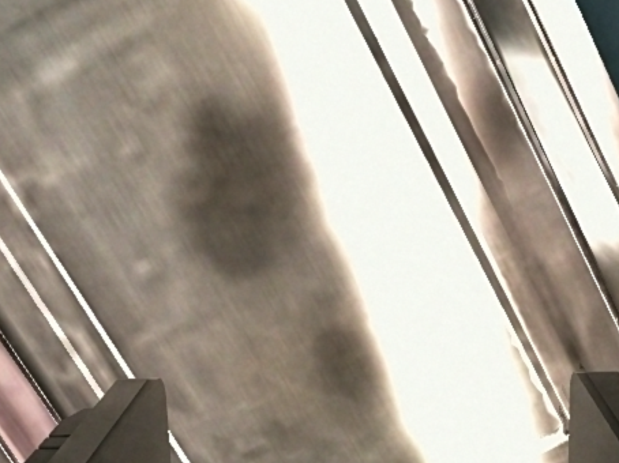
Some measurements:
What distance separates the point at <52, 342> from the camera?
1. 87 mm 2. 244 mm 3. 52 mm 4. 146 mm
2
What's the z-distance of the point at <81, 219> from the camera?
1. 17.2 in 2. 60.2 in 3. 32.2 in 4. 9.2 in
4
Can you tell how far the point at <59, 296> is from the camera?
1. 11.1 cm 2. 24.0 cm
2
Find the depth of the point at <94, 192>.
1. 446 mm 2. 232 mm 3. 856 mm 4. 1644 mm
2
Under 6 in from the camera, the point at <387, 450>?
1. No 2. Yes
1
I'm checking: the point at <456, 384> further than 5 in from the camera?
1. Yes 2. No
1
